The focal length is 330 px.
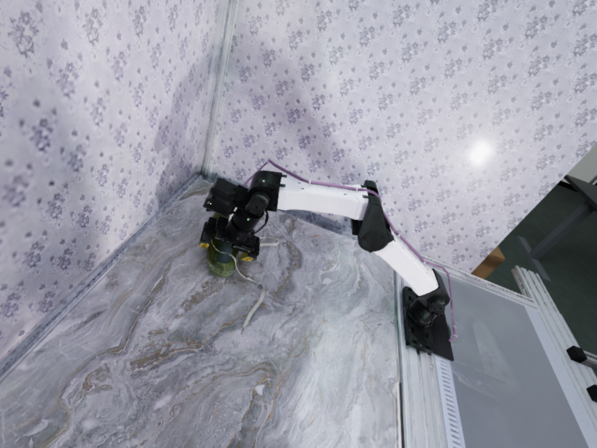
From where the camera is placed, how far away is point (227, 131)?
3.477 ft

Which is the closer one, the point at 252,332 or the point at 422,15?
the point at 252,332

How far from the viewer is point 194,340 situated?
2.166ft

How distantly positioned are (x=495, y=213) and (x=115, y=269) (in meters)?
1.082

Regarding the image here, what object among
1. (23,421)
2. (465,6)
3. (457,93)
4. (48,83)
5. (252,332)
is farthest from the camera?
(457,93)

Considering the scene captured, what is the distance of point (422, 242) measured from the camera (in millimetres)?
1151

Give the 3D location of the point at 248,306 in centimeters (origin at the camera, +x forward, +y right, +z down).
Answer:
(76.8, -12.0, 19.6)

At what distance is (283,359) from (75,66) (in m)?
0.642

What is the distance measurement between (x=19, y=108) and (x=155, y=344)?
1.502ft

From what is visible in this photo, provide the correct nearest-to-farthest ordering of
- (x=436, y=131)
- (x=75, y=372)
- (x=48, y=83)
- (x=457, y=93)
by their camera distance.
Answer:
(x=48, y=83) < (x=75, y=372) < (x=457, y=93) < (x=436, y=131)

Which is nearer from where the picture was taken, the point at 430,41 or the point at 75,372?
the point at 75,372

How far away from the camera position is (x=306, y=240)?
1.024 m

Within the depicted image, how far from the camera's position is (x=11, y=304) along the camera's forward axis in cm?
49.9

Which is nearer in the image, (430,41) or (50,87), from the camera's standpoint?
(50,87)

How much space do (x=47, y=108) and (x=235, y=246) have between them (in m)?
0.446

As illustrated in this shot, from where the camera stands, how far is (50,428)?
1.569ft

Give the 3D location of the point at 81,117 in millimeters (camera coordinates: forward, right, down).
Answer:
(499, -348, -170)

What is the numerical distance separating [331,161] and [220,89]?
0.402m

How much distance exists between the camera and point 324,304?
2.785 feet

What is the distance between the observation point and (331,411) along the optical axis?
2.125ft

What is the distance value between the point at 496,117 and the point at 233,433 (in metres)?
0.964

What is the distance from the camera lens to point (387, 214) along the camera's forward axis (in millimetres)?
1118

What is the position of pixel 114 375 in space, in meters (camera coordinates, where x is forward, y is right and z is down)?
(0.562, -0.330, 0.271)
